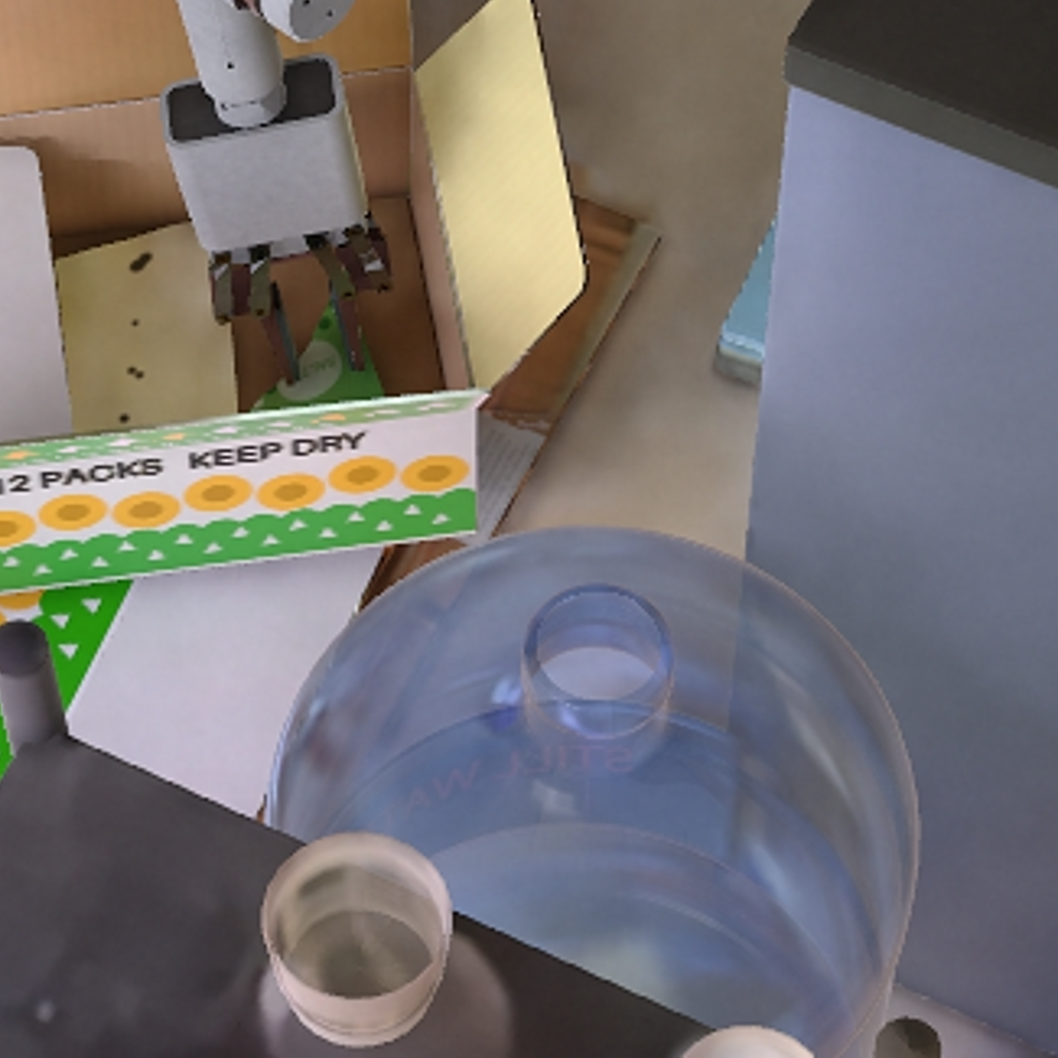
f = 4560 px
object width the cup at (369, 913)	7cm
